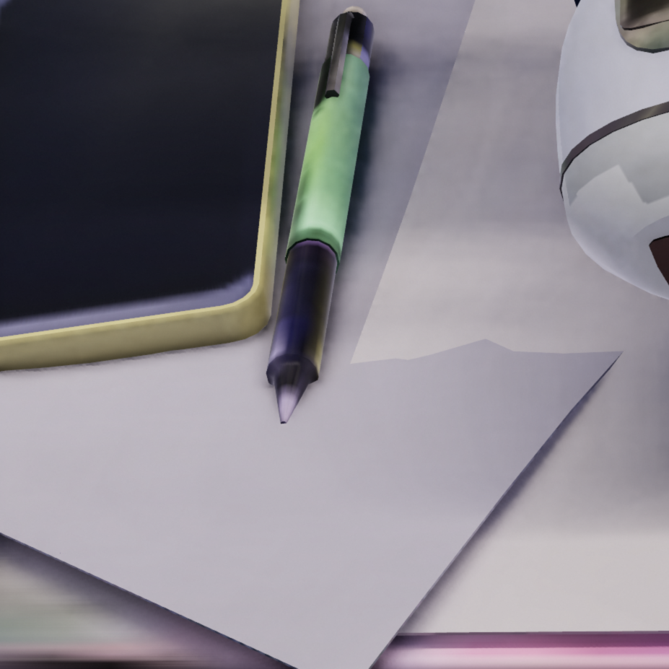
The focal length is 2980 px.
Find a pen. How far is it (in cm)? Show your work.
Position in the image: (320, 184)
Endpoints: (293, 210), (346, 219)
Span in pixels = √((346 - 293)² + (219 - 210)²) = 54 px
True span ≈ 1.1 cm
Depth = focal length × true span / span in pixels = 2980 × 1.1 / 54 = 60.7 cm
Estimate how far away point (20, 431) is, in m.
0.56
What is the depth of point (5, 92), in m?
0.67
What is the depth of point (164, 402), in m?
0.56
